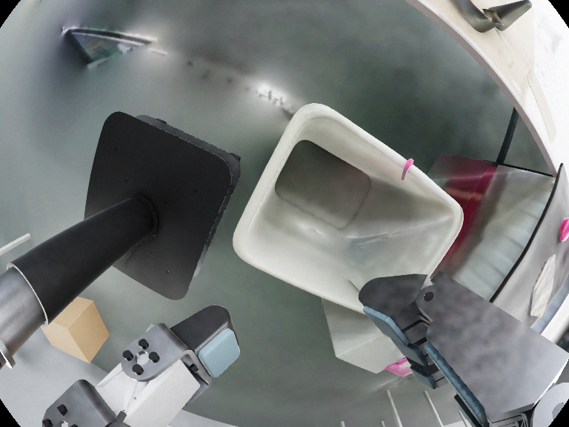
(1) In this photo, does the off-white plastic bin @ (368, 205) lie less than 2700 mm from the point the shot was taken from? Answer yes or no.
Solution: yes
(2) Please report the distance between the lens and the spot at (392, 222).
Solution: roughly 895 mm
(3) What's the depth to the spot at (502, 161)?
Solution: roughly 923 mm
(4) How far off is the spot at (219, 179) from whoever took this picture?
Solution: roughly 721 mm
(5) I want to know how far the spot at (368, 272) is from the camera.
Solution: roughly 872 mm
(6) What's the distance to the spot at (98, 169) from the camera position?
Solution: roughly 693 mm
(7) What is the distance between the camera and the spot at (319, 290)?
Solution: roughly 634 mm
